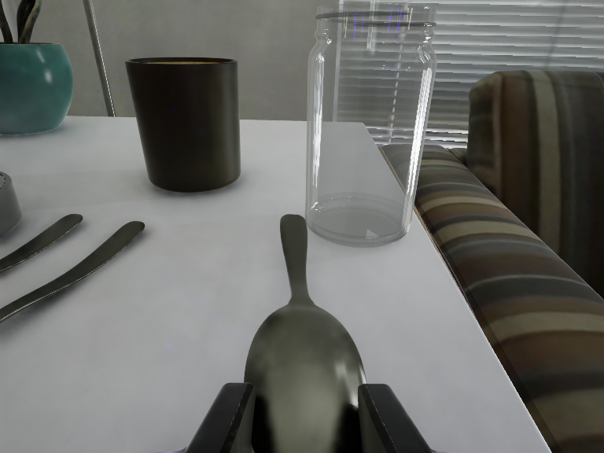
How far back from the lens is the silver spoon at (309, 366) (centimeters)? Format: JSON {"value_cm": 9.4}
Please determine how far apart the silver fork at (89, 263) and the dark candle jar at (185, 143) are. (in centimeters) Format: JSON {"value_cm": 12.3}
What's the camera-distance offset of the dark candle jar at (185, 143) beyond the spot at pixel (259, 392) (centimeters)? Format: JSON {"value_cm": 21.5}
